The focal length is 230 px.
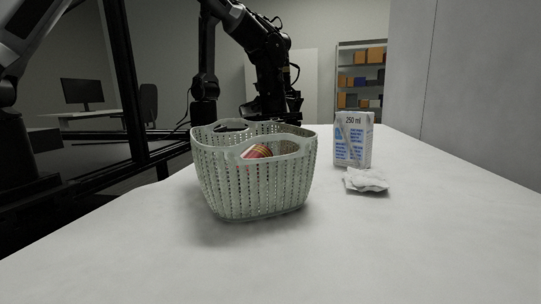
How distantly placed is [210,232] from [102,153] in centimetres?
61.1

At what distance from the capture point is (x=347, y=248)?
22.1 cm

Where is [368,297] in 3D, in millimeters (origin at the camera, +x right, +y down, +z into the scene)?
(71, 105, 168)

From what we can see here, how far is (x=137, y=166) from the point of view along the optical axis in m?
0.607

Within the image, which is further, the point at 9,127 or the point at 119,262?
the point at 9,127

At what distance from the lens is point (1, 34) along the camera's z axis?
0.266 m

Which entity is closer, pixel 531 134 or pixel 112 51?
pixel 531 134

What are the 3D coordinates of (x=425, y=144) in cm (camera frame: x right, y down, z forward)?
(41.6, -2.1, 62.6)

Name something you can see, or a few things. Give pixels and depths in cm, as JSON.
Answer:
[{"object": "basket", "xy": [295, 174], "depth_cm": 27.1}, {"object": "white drink carton", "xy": [344, 146], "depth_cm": 45.1}, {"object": "white waste paper", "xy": [370, 181], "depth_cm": 33.3}]

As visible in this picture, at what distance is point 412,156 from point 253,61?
408 mm

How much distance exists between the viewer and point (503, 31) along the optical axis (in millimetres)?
381

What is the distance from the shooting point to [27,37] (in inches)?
10.96

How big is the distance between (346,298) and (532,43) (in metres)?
0.442

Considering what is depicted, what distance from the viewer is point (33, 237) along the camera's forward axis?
0.645 m

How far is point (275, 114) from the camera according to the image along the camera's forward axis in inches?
19.08

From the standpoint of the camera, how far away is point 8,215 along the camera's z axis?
274 millimetres

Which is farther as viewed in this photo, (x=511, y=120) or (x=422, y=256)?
(x=511, y=120)

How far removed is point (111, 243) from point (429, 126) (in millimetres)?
721
